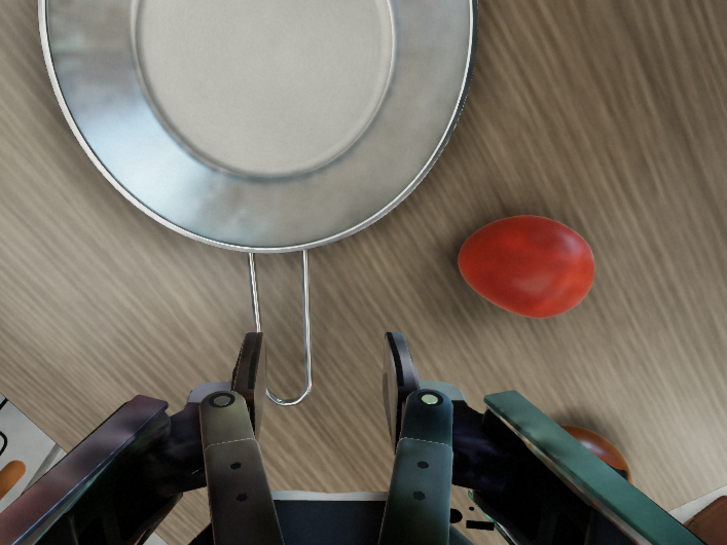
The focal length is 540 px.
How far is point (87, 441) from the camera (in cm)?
12.2
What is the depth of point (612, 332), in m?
0.241
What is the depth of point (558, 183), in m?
0.214
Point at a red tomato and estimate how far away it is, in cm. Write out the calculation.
Position in the image: (555, 257)
Endpoints: (471, 235), (587, 293)
Span in pixels = √((587 − 471)² + (293 − 235)²) = 130 px
Actual span ≈ 4.7 cm
Depth = focal length × actual span ÷ span in pixels = 540 × 4.7 ÷ 130 = 19.5 cm
